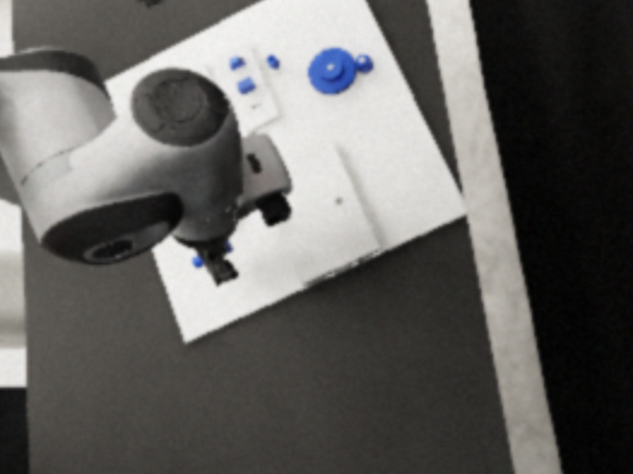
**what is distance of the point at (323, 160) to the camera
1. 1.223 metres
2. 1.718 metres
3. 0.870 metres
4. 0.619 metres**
3

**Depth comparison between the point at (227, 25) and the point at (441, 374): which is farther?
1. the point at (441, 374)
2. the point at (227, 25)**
2

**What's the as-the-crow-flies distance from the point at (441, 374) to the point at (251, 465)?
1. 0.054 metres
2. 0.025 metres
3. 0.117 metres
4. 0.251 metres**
4

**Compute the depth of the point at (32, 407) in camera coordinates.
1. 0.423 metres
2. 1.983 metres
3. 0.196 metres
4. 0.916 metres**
4

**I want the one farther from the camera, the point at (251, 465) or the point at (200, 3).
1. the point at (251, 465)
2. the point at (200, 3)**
2

